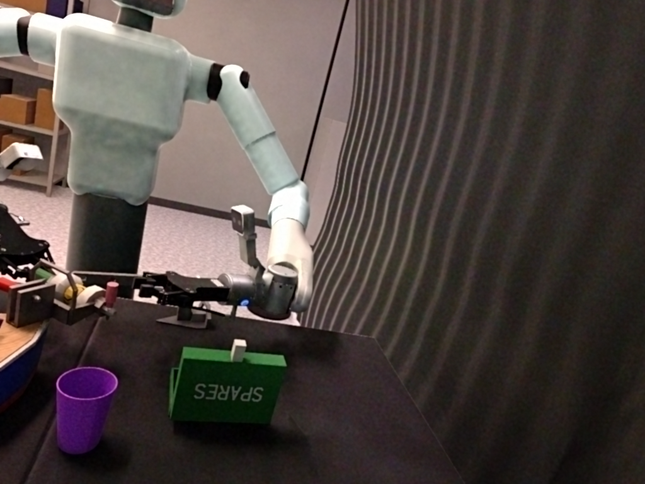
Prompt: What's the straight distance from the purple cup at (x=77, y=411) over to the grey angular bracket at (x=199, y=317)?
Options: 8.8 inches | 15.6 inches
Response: 15.6 inches

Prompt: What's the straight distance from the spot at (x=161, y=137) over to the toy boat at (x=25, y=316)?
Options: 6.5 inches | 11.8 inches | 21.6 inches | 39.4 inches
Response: 21.6 inches

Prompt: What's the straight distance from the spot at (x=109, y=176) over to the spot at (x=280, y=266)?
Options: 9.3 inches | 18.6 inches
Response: 18.6 inches

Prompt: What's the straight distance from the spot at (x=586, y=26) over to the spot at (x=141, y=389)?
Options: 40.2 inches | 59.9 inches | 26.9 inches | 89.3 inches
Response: 40.2 inches

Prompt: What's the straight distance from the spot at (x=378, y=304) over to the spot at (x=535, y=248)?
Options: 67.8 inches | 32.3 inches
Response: 32.3 inches

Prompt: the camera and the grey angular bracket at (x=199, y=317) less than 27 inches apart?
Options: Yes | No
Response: No

